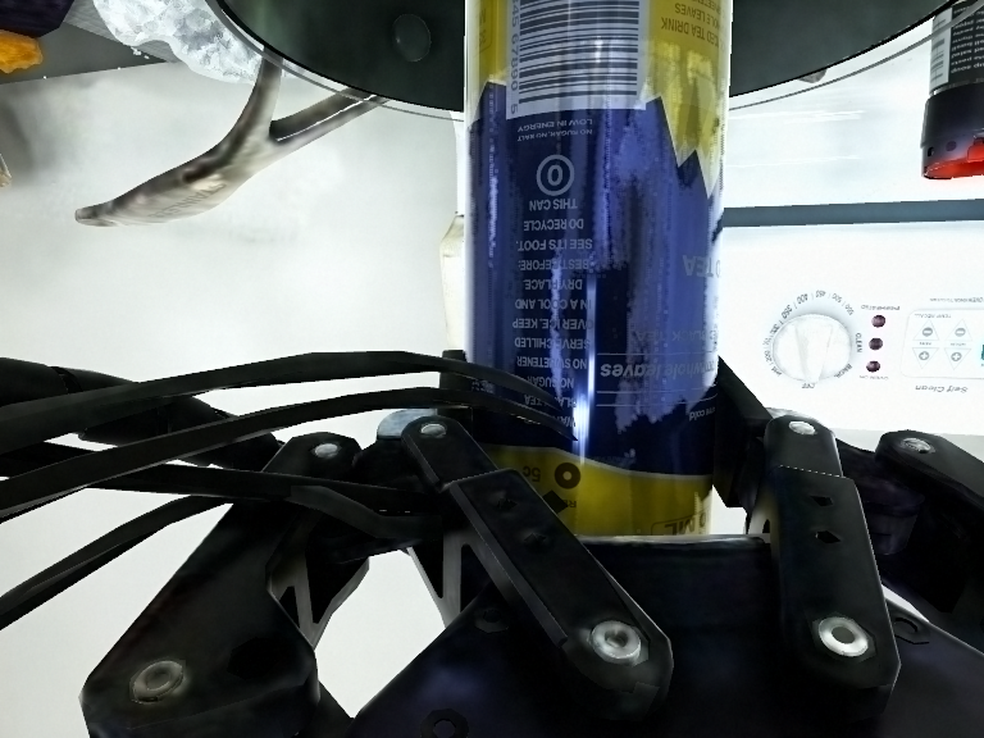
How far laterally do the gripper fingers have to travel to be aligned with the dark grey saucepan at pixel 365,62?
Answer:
5.6 cm to the left
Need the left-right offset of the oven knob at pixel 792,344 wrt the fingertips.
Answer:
21.9 cm to the right
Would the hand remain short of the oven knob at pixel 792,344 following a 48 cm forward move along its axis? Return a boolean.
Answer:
false
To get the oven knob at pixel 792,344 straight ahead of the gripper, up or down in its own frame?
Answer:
down
